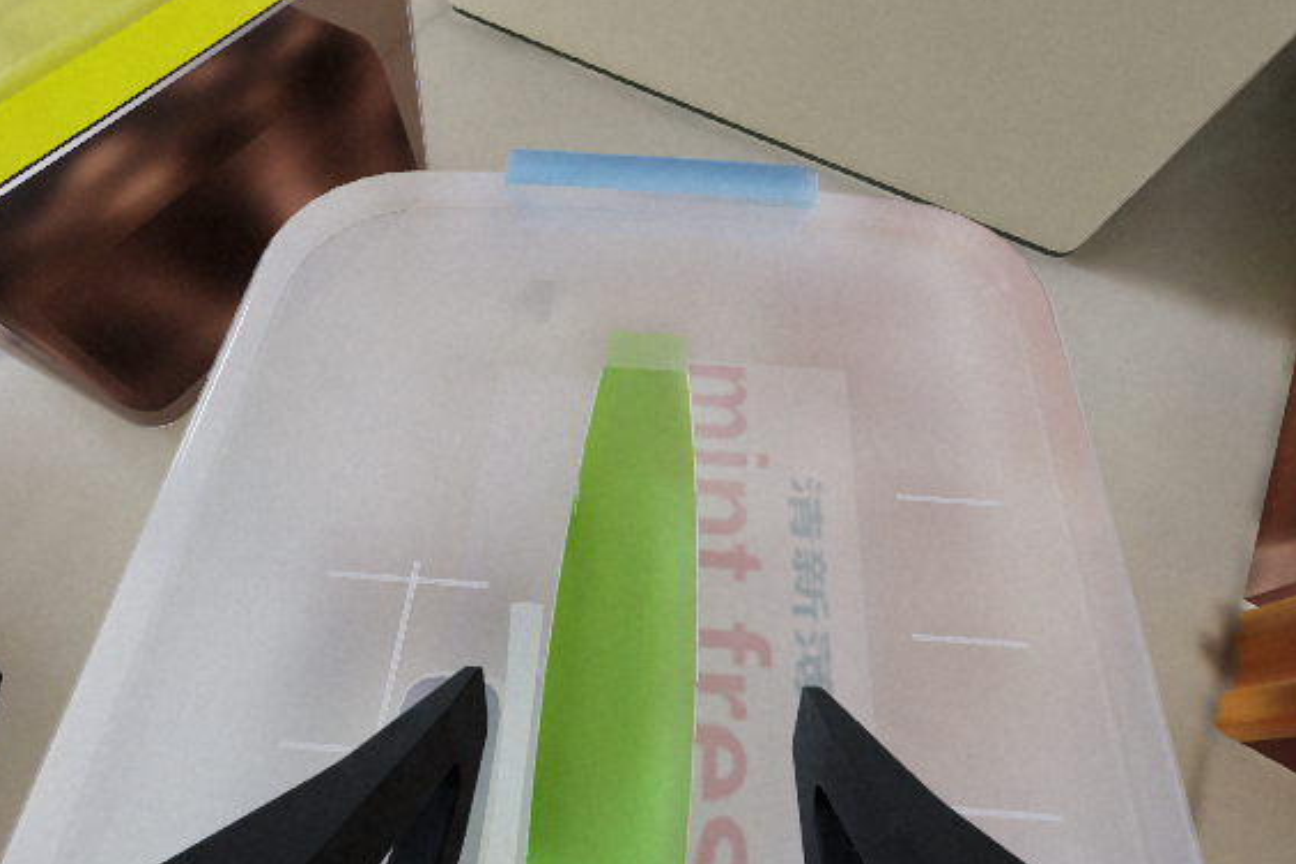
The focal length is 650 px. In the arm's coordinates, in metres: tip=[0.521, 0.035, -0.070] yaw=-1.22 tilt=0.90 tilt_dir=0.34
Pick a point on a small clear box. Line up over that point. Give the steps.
Small clear box: pixel (607, 171)
Where the gripper would land: (639, 709)
Error right in the picture ~ -0.016 m
Error up in the picture ~ 0.135 m
Picture right, in the arm's axes = (cos(yaw), sin(yaw)) = (cos(-1.22), sin(-1.22)) = (0.344, -0.939)
Picture up, in the arm's axes = (-sin(yaw), cos(yaw)) = (0.939, 0.344)
Move = error right * picture right + error up * picture up = -0.016 * (0.344, -0.939) + 0.135 * (0.939, 0.344) = (0.121, 0.061) m
New position = tip + move = (0.521, 0.035) + (0.121, 0.061) = (0.642, 0.096) m
Distance to move = sqrt(0.121**2 + 0.061**2) = 0.136 m
Lined up before the move (within 0.02 m)? 0.136 >= 0.02, so no
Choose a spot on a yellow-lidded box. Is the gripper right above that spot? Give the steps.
Yellow-lidded box: pixel (184, 164)
Where the gripper would land: (639, 709)
Error right in the picture ~ -0.188 m
Error up in the picture ~ 0.199 m
Picture right, in the arm's axes = (cos(yaw), sin(yaw)) = (cos(-1.22), sin(-1.22)) = (0.344, -0.939)
Picture up, in the arm's axes = (-sin(yaw), cos(yaw)) = (0.939, 0.344)
Move = error right * picture right + error up * picture up = -0.188 * (0.344, -0.939) + 0.199 * (0.939, 0.344) = (0.122, 0.245) m
New position = tip + move = (0.521, 0.035) + (0.122, 0.245) = (0.643, 0.280) m
Distance to move = sqrt(0.122**2 + 0.245**2) = 0.274 m
Lined up (within 0.02 m)? 0.274 >= 0.02, so no
